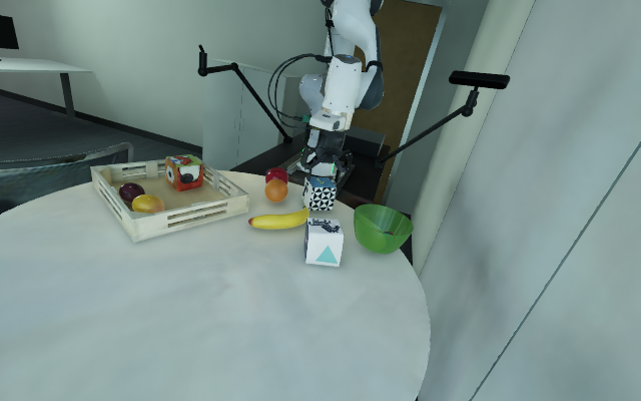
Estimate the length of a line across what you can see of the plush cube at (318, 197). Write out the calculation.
Physical size ~ 10.2 cm
Edges: (317, 210), (320, 177)
Size in the image = sqrt((320 - 317)**2 + (210 - 177)**2) = 33 px
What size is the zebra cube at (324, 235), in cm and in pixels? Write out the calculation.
Physical size ~ 10.5 cm
Edges: (321, 264), (326, 218)
Size in the image = sqrt((326 - 321)**2 + (264 - 218)**2) = 46 px
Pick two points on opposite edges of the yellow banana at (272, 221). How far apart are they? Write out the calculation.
Physical size ~ 15.8 cm
Edges: (252, 226), (309, 214)
Size in the image = sqrt((309 - 252)**2 + (226 - 214)**2) = 58 px
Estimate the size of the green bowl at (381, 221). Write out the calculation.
Physical size ~ 13.7 cm
Edges: (353, 215), (405, 241)
Size in the image = sqrt((405 - 353)**2 + (241 - 215)**2) = 58 px
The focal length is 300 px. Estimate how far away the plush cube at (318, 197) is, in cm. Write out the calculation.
Distance from the camera = focal length * physical size / size in the image = 300 * 10.2 / 33 = 92.7 cm
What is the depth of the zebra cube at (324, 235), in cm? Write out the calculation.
Distance from the camera = focal length * physical size / size in the image = 300 * 10.5 / 46 = 68.5 cm
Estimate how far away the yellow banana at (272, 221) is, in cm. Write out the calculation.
Distance from the camera = focal length * physical size / size in the image = 300 * 15.8 / 58 = 81.7 cm
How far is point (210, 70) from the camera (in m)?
1.17
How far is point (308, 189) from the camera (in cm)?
88.6
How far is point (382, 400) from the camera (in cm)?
42.2
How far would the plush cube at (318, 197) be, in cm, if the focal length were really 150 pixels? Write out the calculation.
Distance from the camera = focal length * physical size / size in the image = 150 * 10.2 / 33 = 46.4 cm
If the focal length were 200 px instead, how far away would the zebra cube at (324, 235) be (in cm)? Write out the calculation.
Distance from the camera = focal length * physical size / size in the image = 200 * 10.5 / 46 = 45.7 cm
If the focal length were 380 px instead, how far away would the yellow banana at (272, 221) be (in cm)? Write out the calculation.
Distance from the camera = focal length * physical size / size in the image = 380 * 15.8 / 58 = 103.5 cm
